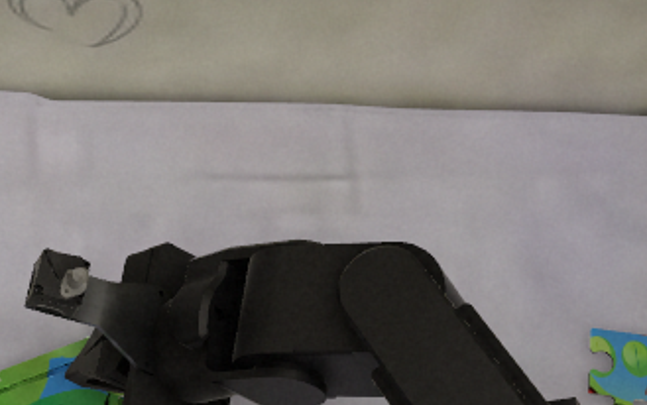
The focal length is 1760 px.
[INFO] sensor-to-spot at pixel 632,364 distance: 107 cm.
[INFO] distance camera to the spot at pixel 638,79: 111 cm.
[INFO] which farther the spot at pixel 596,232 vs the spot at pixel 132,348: The spot at pixel 596,232.
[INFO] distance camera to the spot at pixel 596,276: 109 cm.
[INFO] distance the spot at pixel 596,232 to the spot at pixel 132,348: 34 cm.
